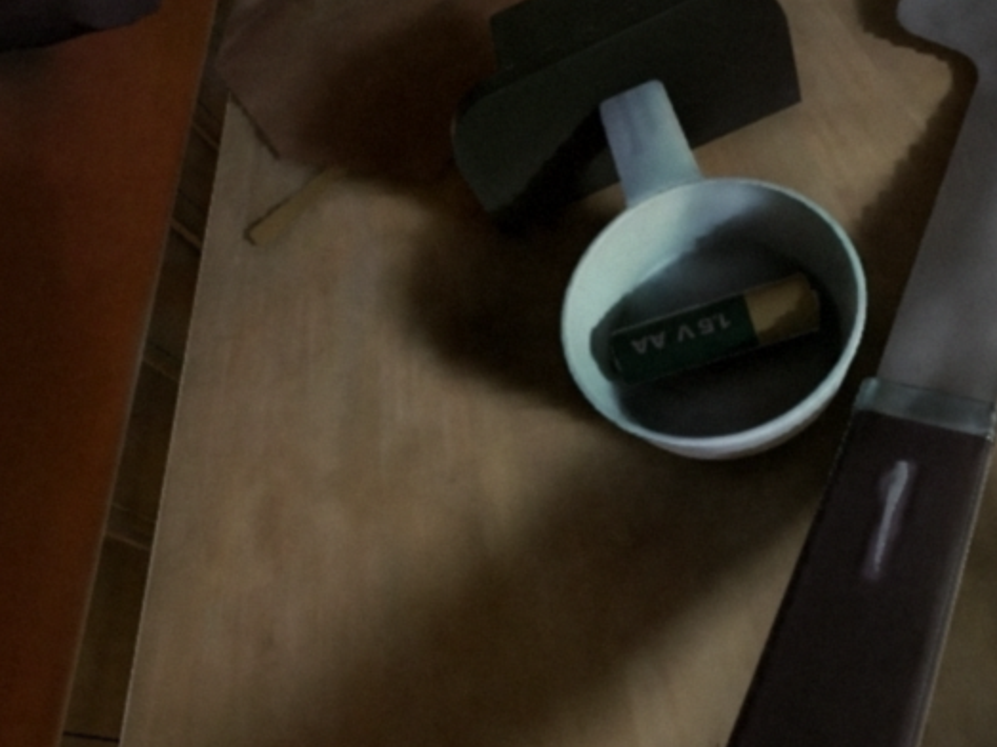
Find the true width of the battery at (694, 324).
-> 1.4 centimetres
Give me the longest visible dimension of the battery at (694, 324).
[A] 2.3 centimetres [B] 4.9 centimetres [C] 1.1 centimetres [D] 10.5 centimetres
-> [B]
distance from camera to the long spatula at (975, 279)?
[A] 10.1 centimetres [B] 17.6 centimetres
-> [B]
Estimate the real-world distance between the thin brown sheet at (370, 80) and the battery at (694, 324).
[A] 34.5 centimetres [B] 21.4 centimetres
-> [B]
